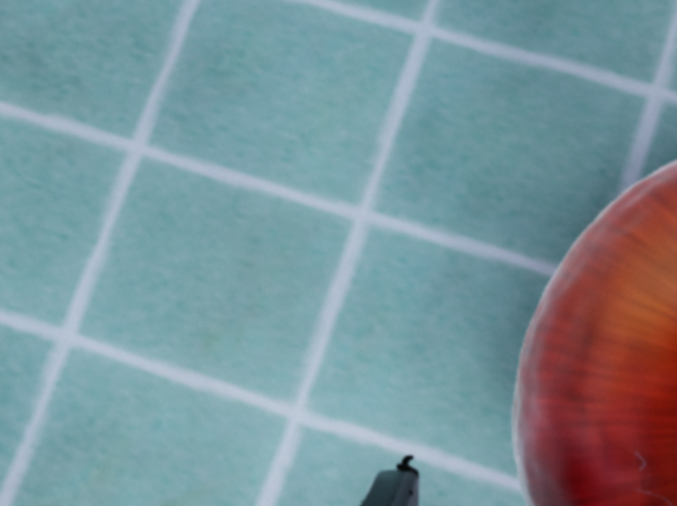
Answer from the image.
* **left/right shift for the point at (298, 65):** left by 8.2 centimeters
* **the point at (471, 433) lateral displacement relative to the gripper:** left by 4.7 centimeters
* **range to the point at (69, 494) from gripper tips:** 13.3 centimeters
* **Wrist-cam up/down from the gripper axis toward the point at (298, 65):** up
* **forward TCP travel left to the point at (298, 65):** 8.8 centimeters
